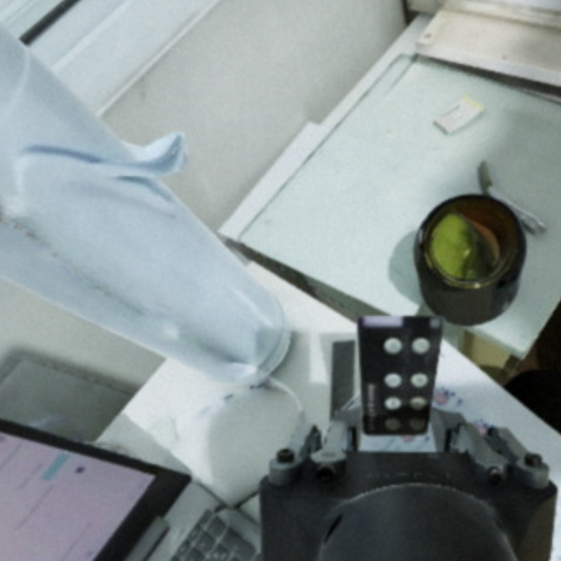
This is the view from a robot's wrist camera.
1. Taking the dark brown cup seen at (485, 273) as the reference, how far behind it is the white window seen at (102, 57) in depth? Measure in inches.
7
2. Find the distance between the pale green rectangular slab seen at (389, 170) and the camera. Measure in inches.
21
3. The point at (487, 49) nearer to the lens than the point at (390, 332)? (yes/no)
No
